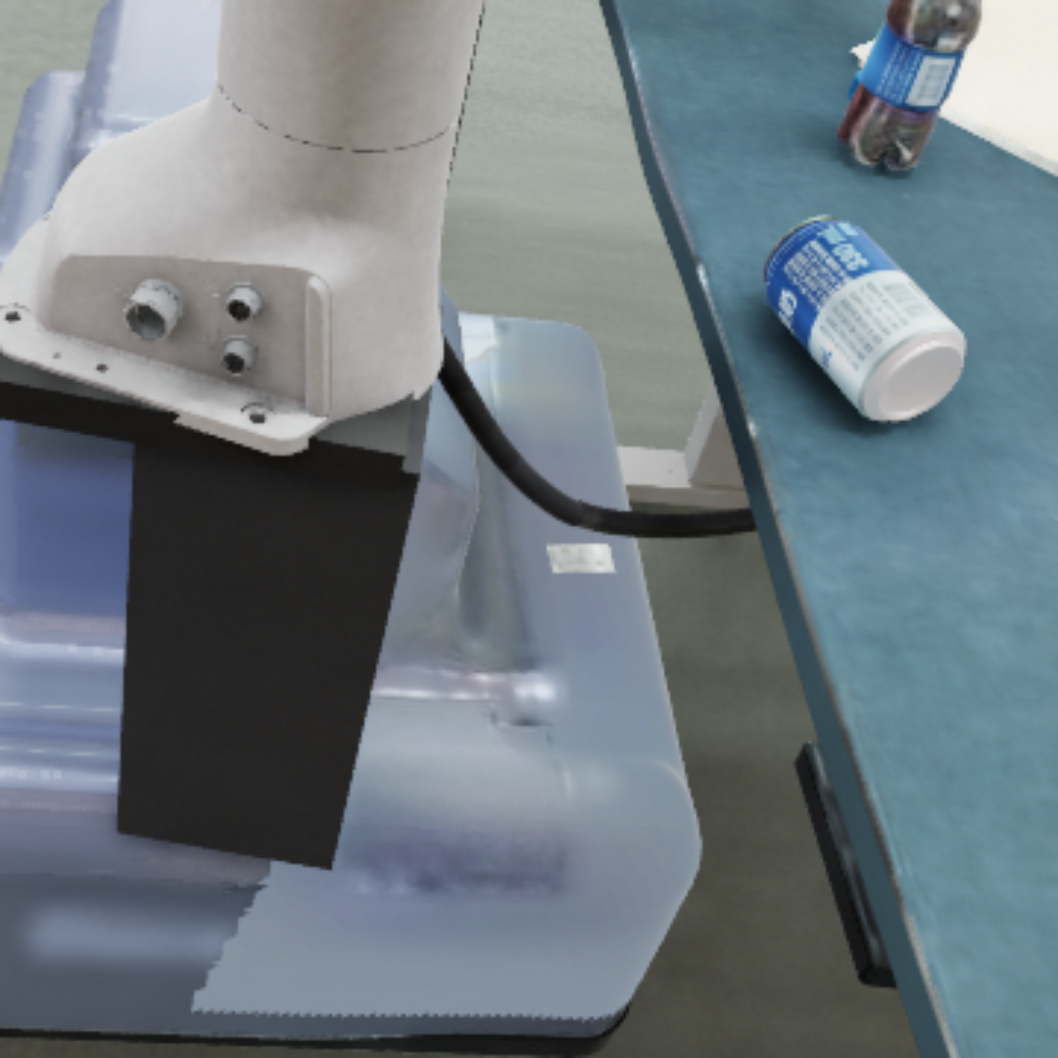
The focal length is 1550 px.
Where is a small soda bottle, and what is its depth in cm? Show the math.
Location: (909, 42)
Endpoints: (867, 60), (950, 94)
Span in pixels = sqrt((950 - 867)^2 + (94 - 60)^2) = 90 px
Real span ≈ 5.6 cm
Depth = focal length * real span / span in pixels = 1550 * 5.6 / 90 = 96.4 cm
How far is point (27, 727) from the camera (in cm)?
103.0
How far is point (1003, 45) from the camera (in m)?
1.18
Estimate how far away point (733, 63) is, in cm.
110.4
